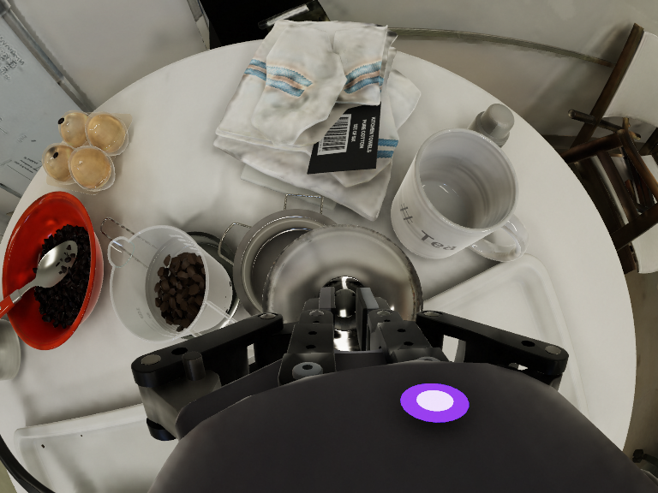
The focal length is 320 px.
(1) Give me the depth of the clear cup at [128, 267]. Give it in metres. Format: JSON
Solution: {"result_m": 0.220}
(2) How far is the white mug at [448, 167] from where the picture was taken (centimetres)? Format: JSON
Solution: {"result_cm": 27.1}
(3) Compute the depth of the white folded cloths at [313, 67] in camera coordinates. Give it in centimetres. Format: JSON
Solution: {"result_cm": 27.4}
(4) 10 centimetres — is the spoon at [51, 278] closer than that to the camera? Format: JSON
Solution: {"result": false}
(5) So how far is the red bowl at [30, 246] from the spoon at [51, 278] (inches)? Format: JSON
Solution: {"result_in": 2.3}
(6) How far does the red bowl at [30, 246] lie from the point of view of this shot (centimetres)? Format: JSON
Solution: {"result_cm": 26.5}
